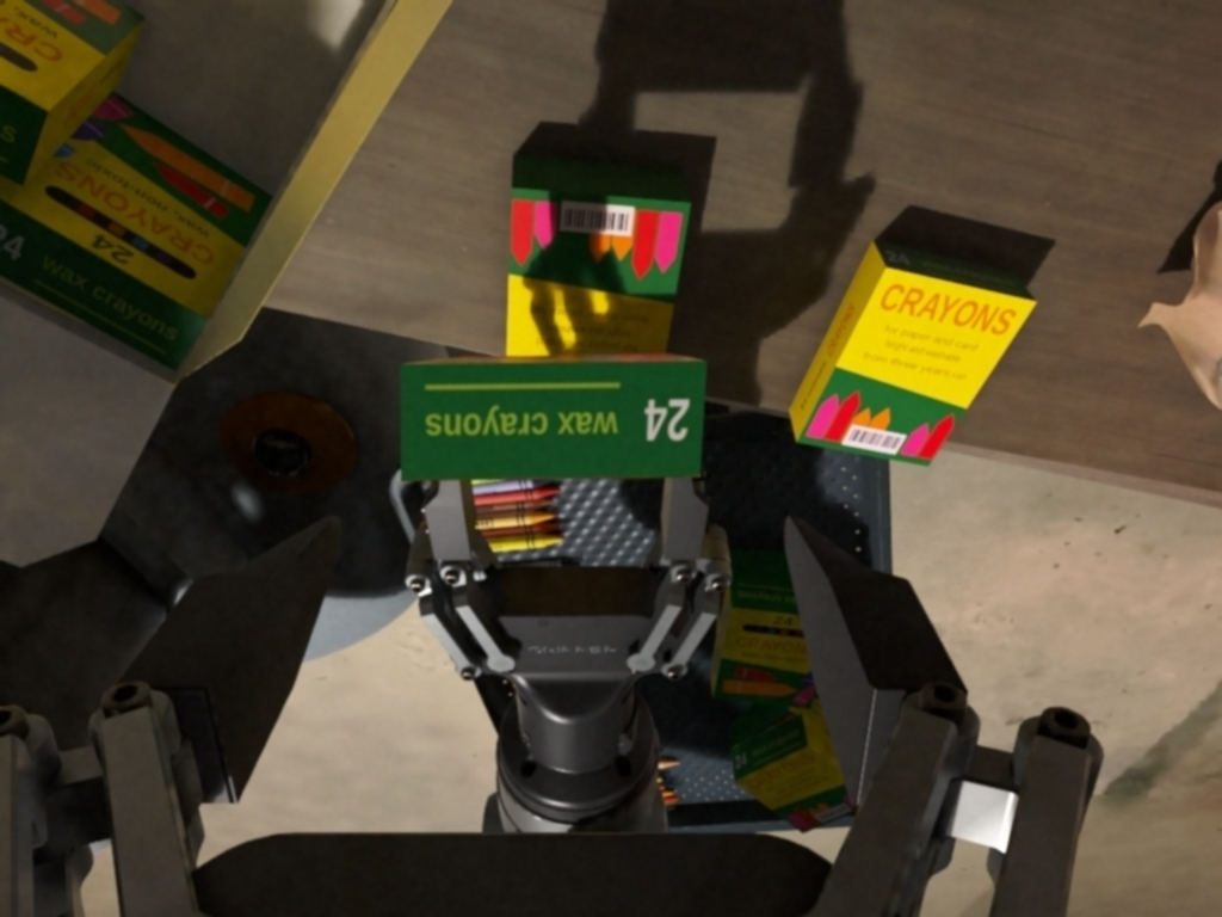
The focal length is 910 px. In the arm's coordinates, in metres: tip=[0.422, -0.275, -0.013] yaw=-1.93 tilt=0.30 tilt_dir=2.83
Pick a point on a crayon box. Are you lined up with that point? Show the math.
Crayon box: at (606, 423)
Where the gripper would land: (568, 411)
Error right in the image ≈ 0.008 m
Error up in the image ≈ -0.002 m
Image right, in the arm's axes = (cos(yaw), sin(yaw)) = (cos(-1.93), sin(-1.93)) = (-0.352, -0.936)
Image up, in the arm's axes = (-sin(yaw), cos(yaw)) = (0.936, -0.352)
Move = error right * image right + error up * image up = 0.008 * (-0.352, -0.936) + (-0.002) * (0.936, -0.352) = (-0.005, -0.007) m
New position = tip + move = (0.422, -0.275) + (-0.005, -0.007) = (0.417, -0.282) m
Distance to move = sqrt((-0.005)^2 + (-0.007)^2) = 0.009 m
Lined up (within 0.02 m)? 0.009 < 0.02, so yes
